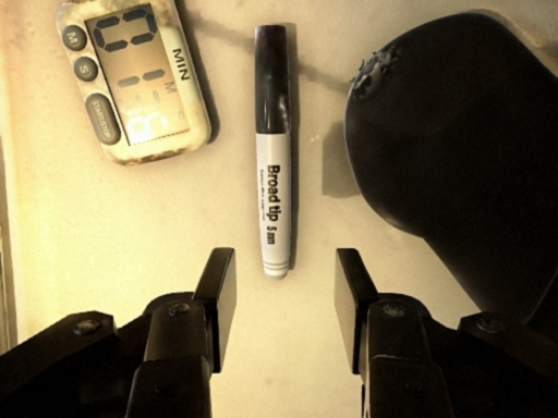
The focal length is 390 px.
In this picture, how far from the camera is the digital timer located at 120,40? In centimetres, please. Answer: Around 19.4 centimetres.
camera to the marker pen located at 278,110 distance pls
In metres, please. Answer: Around 0.199 metres.
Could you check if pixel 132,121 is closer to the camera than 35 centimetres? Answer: Yep.
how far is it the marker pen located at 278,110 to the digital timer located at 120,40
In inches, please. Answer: Around 3.4 inches.
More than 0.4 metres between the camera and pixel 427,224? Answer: Nope.
